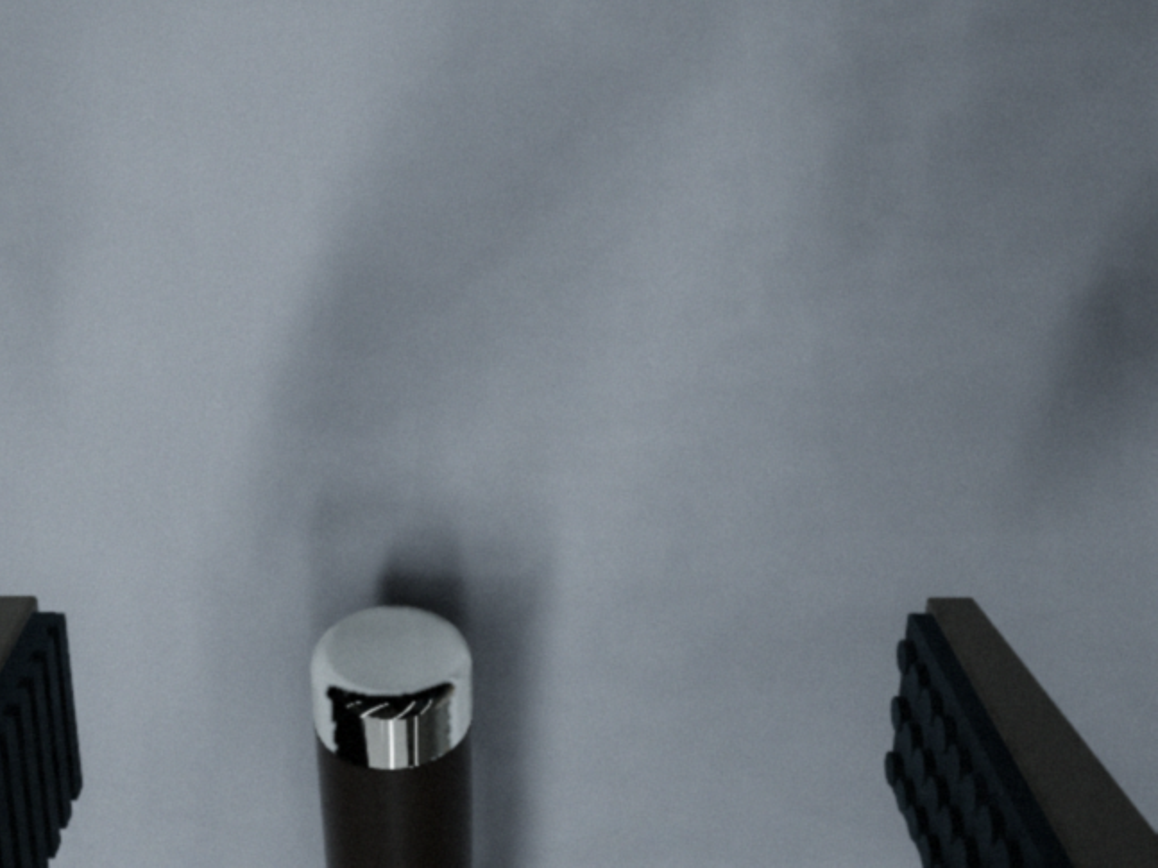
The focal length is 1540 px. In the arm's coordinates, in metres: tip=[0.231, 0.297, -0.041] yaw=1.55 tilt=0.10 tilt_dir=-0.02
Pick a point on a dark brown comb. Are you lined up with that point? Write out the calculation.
Dark brown comb: at (360, 695)
Where the gripper would land: (479, 480)
Gap right in the image ≈ -0.014 m
Gap up in the image ≈ -0.014 m
Image right, in the arm's axes = (cos(yaw), sin(yaw)) = (cos(1.55), sin(1.55)) = (0.021, 1.000)
Image up, in the arm's axes = (-sin(yaw), cos(yaw)) = (-1.000, 0.021)
Move = gap right × image right + gap up × image up = -0.014 × (0.021, 1.000) + (-0.014) × (-1.000, 0.021) = (0.014, -0.014) m
New position = tip + move = (0.231, 0.297) + (0.014, -0.014) = (0.245, 0.283) m
Distance to move = √(0.014² + (-0.014)²) = 0.01980 m
Lined up (within 0.02 m)? 0.01980 < 0.02, so yes
